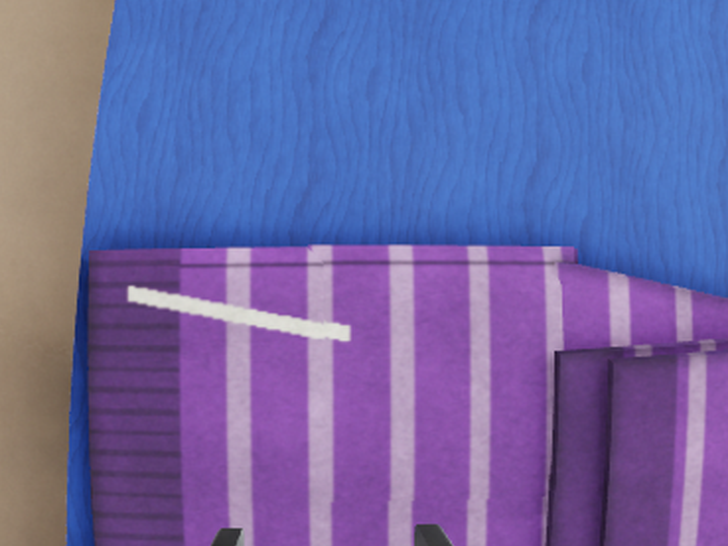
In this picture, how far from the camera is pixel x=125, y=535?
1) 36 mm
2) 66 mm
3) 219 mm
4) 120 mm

3) 219 mm

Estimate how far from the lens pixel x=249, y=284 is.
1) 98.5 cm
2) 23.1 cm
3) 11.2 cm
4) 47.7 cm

2) 23.1 cm

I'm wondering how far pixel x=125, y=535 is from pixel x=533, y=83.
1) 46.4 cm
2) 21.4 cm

2) 21.4 cm

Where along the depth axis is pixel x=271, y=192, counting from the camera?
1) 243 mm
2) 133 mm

1) 243 mm

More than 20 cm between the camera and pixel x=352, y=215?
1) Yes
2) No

1) Yes

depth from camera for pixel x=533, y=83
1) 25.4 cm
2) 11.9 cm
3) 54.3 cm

1) 25.4 cm

